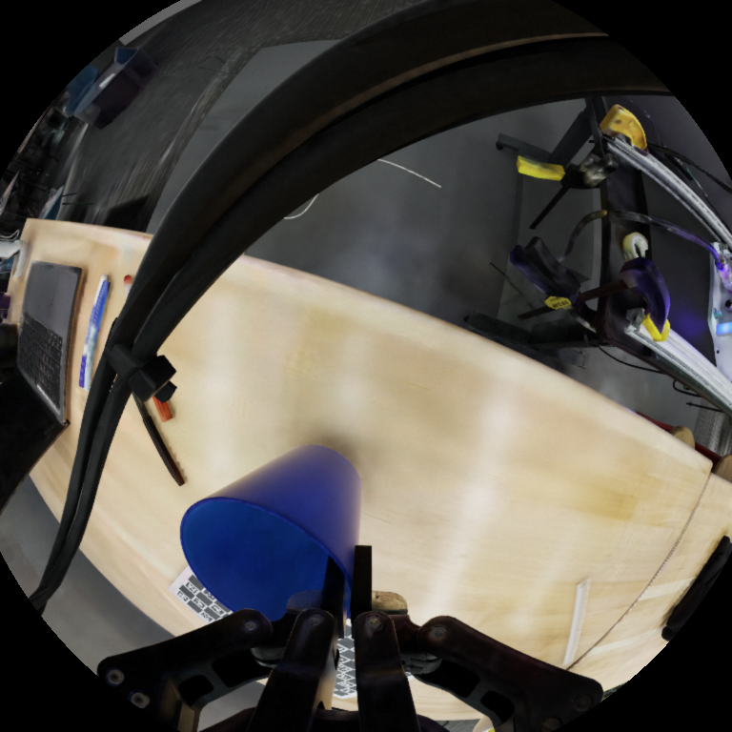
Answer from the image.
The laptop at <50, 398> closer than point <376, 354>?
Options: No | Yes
No
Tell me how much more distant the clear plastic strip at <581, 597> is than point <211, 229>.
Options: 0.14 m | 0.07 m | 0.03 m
0.14 m
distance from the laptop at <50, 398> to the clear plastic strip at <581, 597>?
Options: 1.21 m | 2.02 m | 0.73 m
0.73 m
